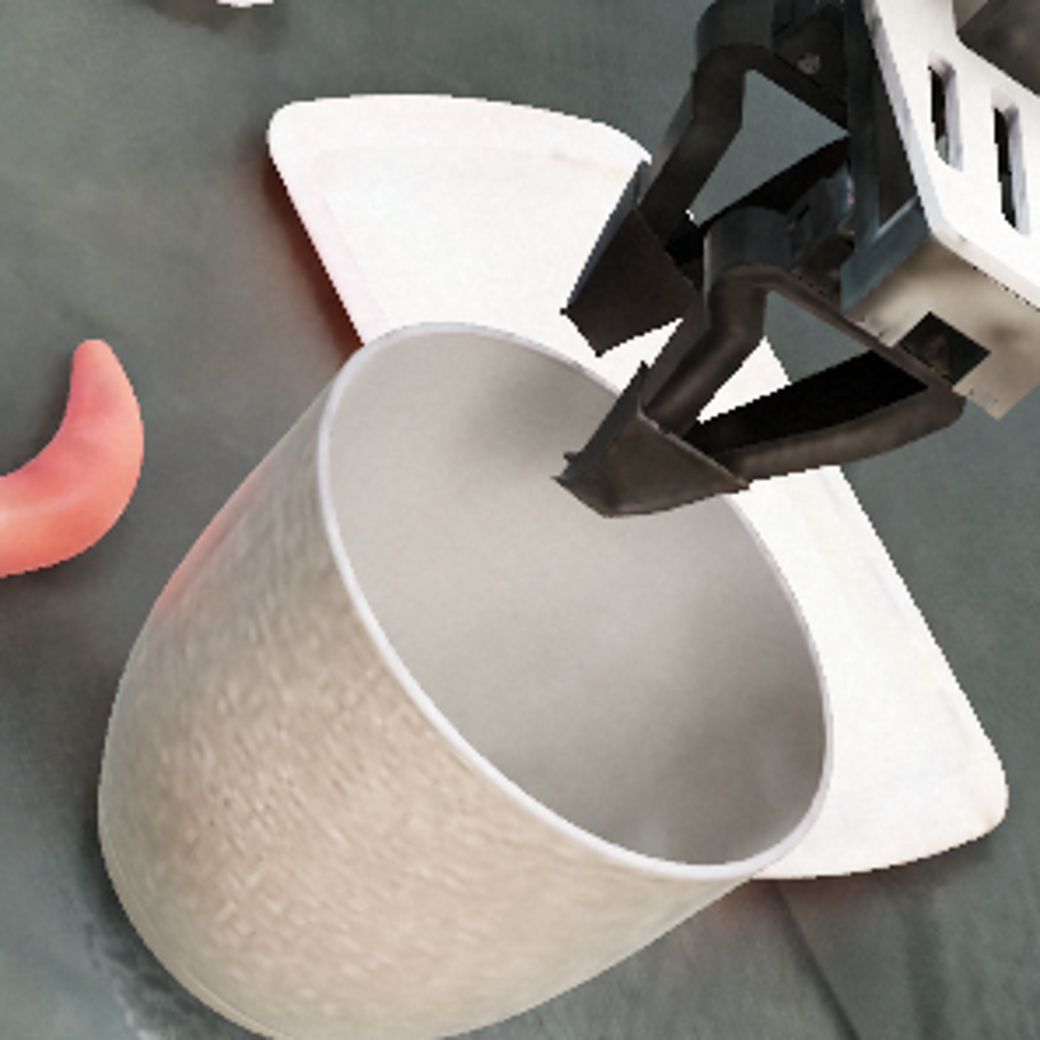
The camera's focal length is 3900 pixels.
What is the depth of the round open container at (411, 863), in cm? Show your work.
Physical size ~ 11.3 cm
Edges: (220, 511), (657, 934)
Size in pixels = sqrt((657 - 220)**2 + (934 - 511)**2) = 608 px
Distance from the camera = focal length * physical size / size in pixels = 3900 * 11.3 / 608 = 72.5 cm
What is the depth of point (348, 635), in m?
0.702
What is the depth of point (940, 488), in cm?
105.2
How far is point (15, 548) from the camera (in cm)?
80.4
